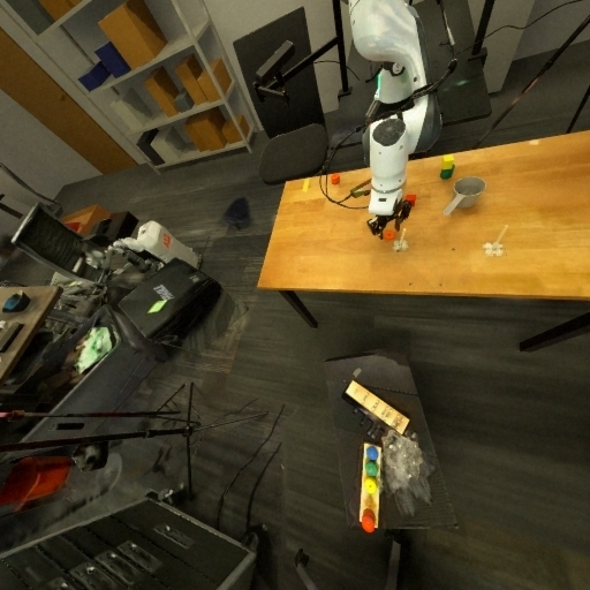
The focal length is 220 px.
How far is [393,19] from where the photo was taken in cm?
46.8

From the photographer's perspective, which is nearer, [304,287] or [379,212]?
[379,212]

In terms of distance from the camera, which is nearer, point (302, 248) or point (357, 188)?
point (357, 188)

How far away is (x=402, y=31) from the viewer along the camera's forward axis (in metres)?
0.476

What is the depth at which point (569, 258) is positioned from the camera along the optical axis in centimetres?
59.3

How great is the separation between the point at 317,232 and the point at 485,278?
22.63 inches

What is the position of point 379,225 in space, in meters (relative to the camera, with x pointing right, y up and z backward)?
(0.282, 0.232, -0.739)

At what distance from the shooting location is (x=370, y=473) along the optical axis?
2.308 feet

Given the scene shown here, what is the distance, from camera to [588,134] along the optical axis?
2.361 feet

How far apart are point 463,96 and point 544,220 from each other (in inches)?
24.83

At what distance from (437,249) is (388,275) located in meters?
0.174

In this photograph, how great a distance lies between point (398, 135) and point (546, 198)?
1.899 ft

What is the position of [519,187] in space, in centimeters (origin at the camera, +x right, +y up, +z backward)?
(72.7, 35.0, -72.0)

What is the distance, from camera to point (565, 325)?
807 mm

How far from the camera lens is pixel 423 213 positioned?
31.23 inches

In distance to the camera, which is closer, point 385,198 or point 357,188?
point 385,198

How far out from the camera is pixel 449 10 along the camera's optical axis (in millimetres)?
1187
